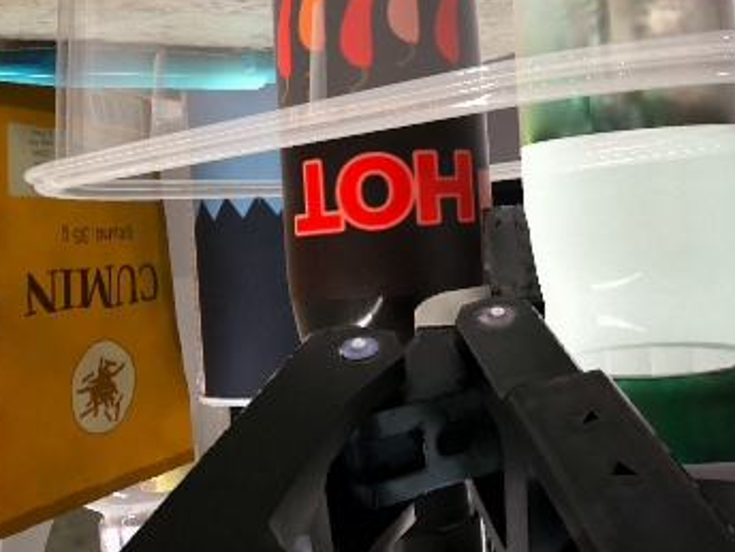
1. left or right for the point at <325, 238>
A) left B) right
A
2. Please give the horizontal and the vertical move that line up the jaws with the point at <63, 471>.
A) right 17.9 centimeters and up 15.3 centimeters B) left 17.9 centimeters and up 15.3 centimeters C) right 17.9 centimeters and down 15.3 centimeters D) left 17.9 centimeters and down 15.3 centimeters
D
3. Sideways, where's the blue rod at pixel <5, 67> compared to the fingertips?
A) right 17.8 centimeters B) left 17.8 centimeters
B
4. What is the remaining forward travel for the fingers to reach the blue rod at pixel <5, 67>?
A) 31.1 centimeters B) 15.1 centimeters
B
5. Does the TCP fall short of the point at <63, 471> after 7 centimeters along its heading?
A) Yes B) No
A
